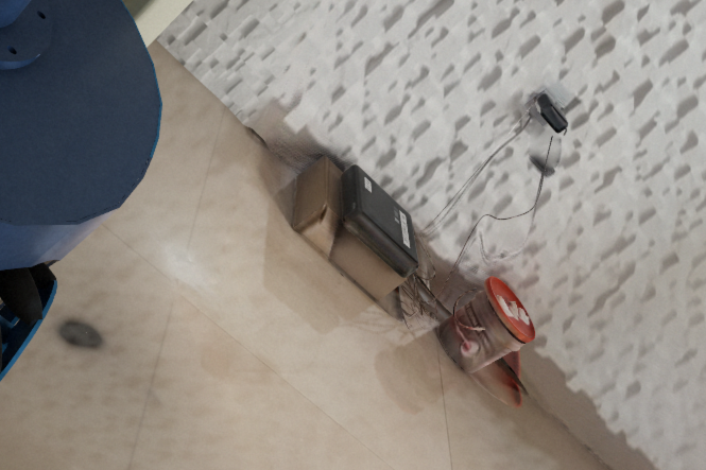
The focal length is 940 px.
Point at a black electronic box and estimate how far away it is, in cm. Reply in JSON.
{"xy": [380, 228], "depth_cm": 170.0}
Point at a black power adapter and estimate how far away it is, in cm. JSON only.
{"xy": [552, 118], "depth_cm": 174.2}
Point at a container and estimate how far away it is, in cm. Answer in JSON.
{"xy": [528, 332], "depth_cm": 194.1}
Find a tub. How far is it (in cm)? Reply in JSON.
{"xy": [477, 328], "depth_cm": 187.6}
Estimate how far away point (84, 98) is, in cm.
83.6
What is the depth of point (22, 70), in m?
0.784
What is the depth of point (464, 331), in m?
1.932
